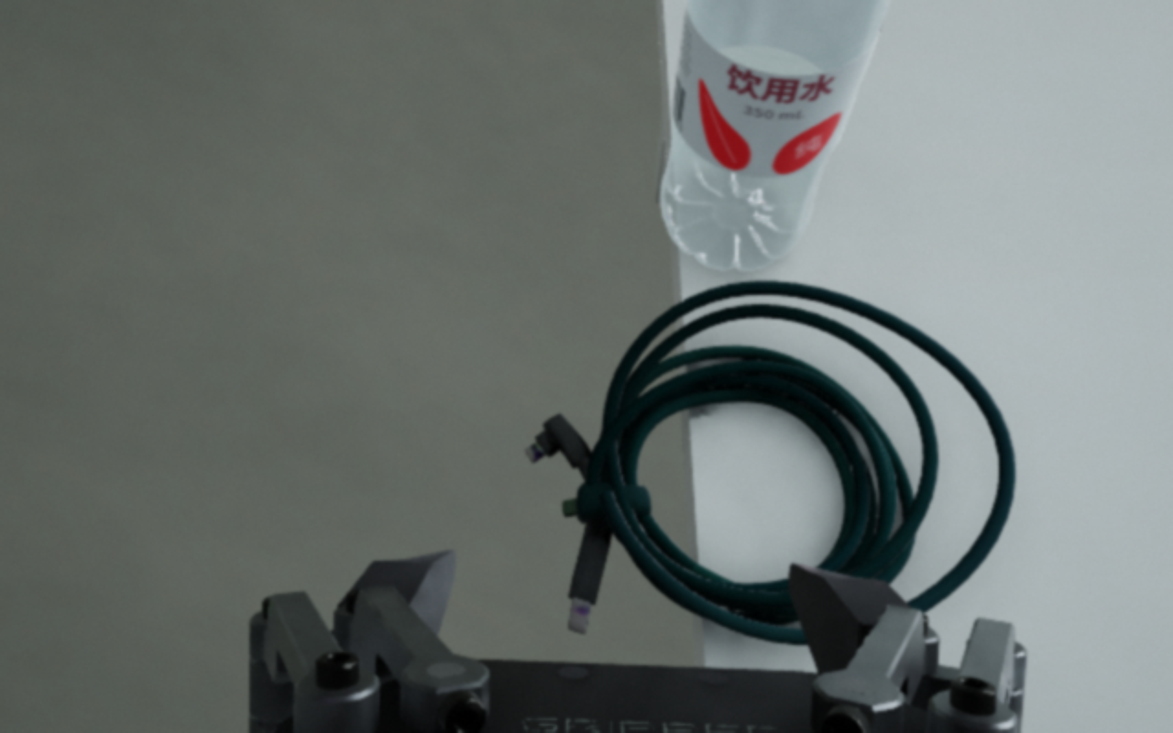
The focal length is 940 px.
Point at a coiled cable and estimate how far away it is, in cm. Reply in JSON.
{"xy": [668, 572], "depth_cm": 27.9}
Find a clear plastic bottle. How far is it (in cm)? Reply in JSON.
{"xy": [778, 98], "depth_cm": 26.4}
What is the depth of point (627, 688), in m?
0.130
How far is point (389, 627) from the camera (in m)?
0.133
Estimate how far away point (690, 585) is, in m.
0.279
